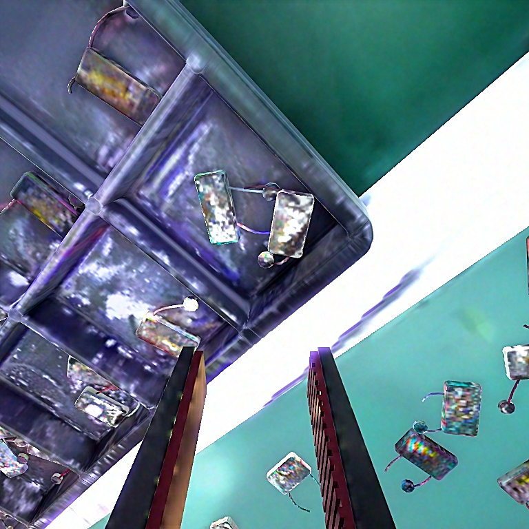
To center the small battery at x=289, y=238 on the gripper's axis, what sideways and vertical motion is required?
Right 0.5 in, up 1.6 in.

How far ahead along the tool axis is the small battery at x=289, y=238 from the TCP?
1.4 in.

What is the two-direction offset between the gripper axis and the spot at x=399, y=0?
Right 2.5 in, up 5.3 in.

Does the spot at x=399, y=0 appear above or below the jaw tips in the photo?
Above.

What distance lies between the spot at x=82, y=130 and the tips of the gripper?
4.7 in.

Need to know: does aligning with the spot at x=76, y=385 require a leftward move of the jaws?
Yes.

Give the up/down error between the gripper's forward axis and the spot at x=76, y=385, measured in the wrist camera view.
Down 2.1 in.

